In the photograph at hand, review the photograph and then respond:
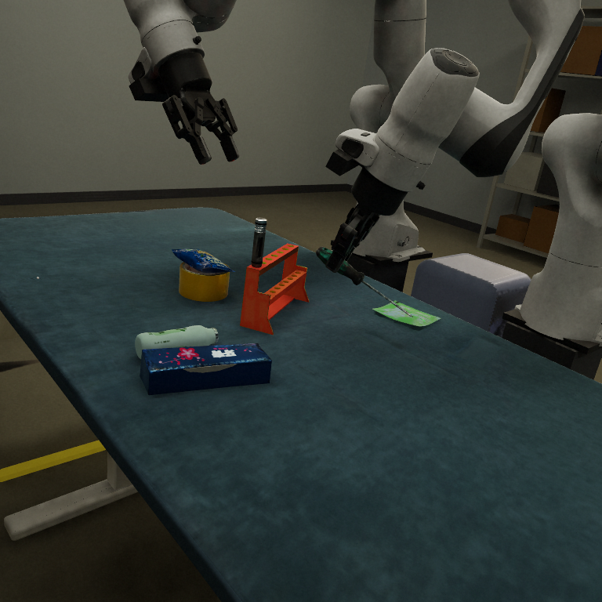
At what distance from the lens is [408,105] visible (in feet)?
2.451

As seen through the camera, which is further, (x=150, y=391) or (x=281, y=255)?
(x=281, y=255)

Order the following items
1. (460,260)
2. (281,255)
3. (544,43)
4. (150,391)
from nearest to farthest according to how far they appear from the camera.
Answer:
(150,391) < (544,43) < (281,255) < (460,260)

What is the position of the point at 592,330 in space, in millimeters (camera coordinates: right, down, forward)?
(526, 53, 1039)

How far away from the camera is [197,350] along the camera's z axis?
2.492 feet

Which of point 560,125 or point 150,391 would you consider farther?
point 560,125

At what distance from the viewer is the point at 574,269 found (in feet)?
3.341

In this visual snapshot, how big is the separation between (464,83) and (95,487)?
1357mm

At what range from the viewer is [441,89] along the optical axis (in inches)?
28.48

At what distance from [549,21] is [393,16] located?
47.4 centimetres

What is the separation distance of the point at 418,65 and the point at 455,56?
4.9 centimetres

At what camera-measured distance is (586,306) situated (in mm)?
1029

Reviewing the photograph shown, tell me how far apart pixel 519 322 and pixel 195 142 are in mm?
684

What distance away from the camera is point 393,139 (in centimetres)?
77.2

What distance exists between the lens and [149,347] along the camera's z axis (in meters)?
0.774

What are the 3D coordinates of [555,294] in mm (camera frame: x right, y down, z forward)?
(462, -12, 1047)

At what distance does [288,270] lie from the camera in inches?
42.04

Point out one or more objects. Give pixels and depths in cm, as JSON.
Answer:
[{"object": "blue cookie pack", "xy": [186, 255], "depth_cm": 102.4}, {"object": "dark blue box", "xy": [220, 373], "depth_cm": 74.5}, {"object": "orange rack", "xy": [262, 303], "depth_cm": 91.0}, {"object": "green handled screwdriver", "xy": [347, 270], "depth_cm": 91.6}, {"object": "yellow tape roll", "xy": [201, 291], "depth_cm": 100.3}]
